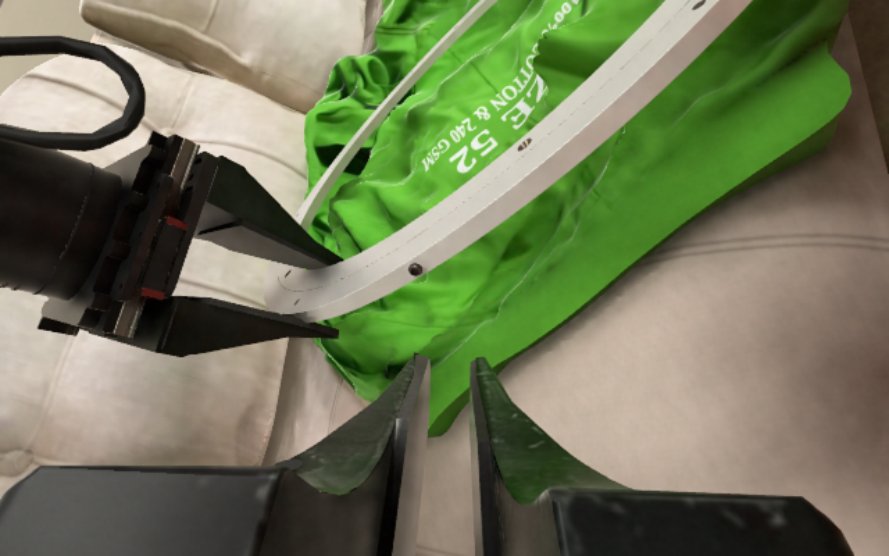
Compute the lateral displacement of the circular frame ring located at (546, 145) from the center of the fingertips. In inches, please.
right 1.1 in
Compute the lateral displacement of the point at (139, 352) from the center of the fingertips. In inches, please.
left 10.7 in
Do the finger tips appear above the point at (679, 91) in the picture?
no
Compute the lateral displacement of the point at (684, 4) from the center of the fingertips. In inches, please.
right 2.6 in
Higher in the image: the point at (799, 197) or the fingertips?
the point at (799, 197)
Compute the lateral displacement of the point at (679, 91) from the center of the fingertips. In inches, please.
right 5.1 in
